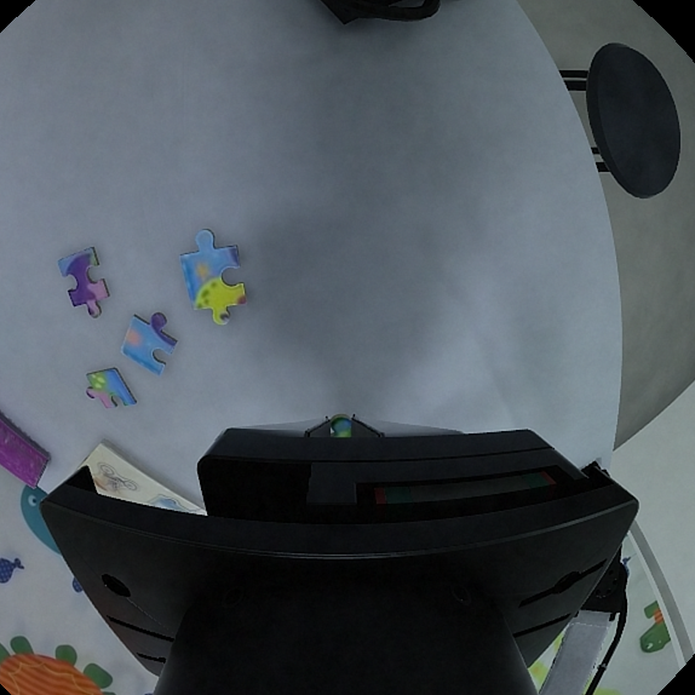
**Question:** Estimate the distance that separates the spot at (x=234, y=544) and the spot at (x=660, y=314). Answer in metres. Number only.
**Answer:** 1.976

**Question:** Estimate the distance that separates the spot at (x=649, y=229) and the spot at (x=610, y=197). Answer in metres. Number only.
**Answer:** 0.325

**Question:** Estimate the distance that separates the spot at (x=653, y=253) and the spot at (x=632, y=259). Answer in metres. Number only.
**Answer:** 0.171

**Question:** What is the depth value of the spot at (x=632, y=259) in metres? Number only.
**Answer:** 0.942

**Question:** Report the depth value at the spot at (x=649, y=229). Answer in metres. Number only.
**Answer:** 0.869

